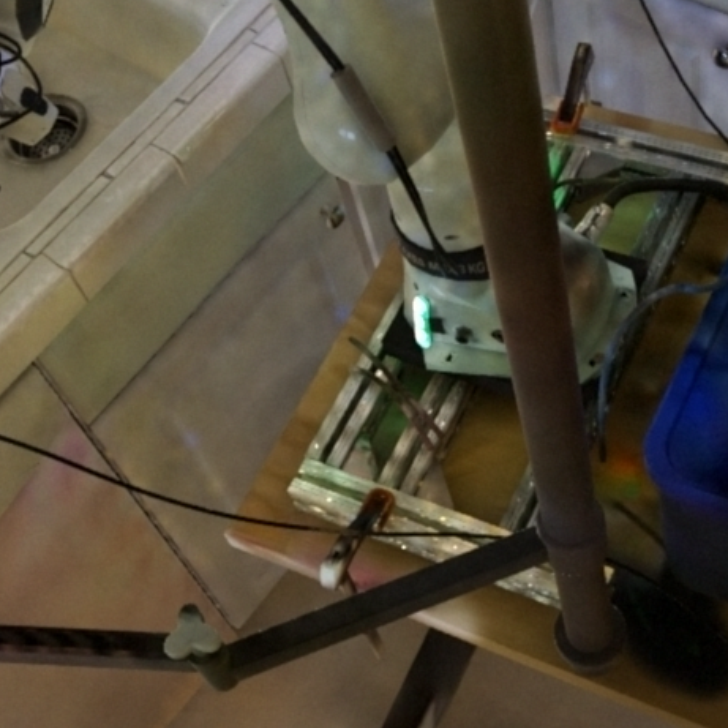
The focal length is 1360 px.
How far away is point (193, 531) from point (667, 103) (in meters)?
0.831

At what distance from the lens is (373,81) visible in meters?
0.956

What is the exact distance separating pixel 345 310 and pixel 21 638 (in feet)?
2.902

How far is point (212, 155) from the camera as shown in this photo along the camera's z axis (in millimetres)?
1380

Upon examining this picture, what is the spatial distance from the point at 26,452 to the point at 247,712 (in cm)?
78.2

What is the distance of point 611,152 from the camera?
139.7 cm

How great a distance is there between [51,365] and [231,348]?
284 mm

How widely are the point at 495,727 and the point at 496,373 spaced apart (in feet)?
2.745

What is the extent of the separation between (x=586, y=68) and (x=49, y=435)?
2.203ft

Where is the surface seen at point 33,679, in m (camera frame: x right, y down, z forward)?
(-0.379, 0.363, 1.568)

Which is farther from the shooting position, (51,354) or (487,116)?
(51,354)

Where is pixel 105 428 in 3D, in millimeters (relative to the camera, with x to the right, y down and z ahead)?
(-280, 70, 1474)

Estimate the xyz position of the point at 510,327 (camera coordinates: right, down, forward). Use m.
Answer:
(0.077, -0.019, 0.715)

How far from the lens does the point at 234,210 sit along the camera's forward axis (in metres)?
1.470

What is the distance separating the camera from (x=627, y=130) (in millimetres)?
1409

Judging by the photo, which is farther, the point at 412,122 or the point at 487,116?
the point at 412,122

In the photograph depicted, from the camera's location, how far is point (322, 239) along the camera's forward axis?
1.641 meters

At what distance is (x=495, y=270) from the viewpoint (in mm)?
677

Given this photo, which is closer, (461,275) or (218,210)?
(461,275)

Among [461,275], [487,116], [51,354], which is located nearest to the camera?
[487,116]

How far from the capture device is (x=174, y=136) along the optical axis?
135.8 centimetres

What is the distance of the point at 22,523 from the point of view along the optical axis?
4.638ft

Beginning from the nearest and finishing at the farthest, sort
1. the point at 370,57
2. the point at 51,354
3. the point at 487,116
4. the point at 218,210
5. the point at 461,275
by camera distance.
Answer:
the point at 487,116 → the point at 370,57 → the point at 461,275 → the point at 51,354 → the point at 218,210
